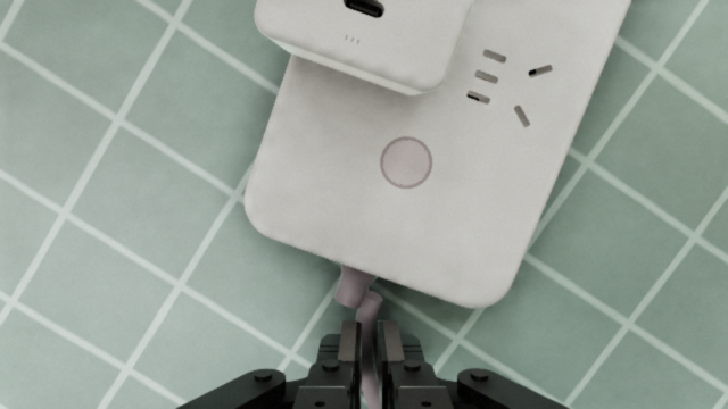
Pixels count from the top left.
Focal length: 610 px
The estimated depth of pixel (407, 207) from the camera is 190 millimeters.
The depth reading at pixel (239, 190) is 217 millimeters.
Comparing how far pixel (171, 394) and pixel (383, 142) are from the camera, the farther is pixel (171, 394).
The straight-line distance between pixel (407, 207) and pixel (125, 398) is 132 millimeters.
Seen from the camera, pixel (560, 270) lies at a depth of 222 millimeters.
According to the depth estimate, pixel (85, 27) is 208 millimeters from the camera.
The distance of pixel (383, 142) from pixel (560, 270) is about 85 millimeters.
